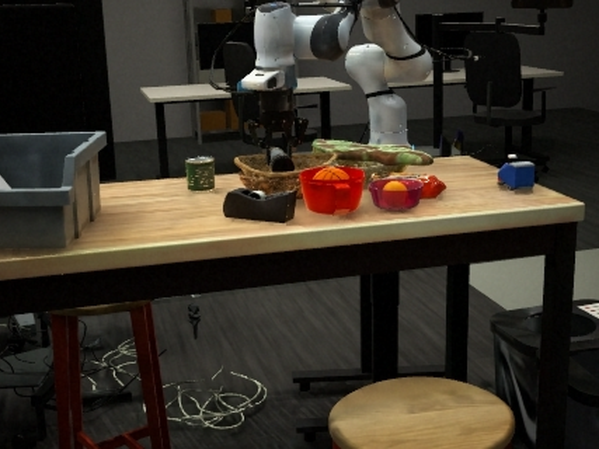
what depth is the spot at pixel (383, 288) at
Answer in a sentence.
The z-distance from the camera to the spot at pixel (383, 288) is 2.80m.

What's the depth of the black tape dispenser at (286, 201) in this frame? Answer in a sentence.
Along the camera's viewing axis, the black tape dispenser at (286, 201) is 1.78m out.

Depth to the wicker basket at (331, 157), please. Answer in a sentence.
The depth of the wicker basket at (331, 157) is 1.98m.

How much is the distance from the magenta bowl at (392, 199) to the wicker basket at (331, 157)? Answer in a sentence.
The real-world distance between the magenta bowl at (392, 199) and the wicker basket at (331, 157) is approximately 0.20m.

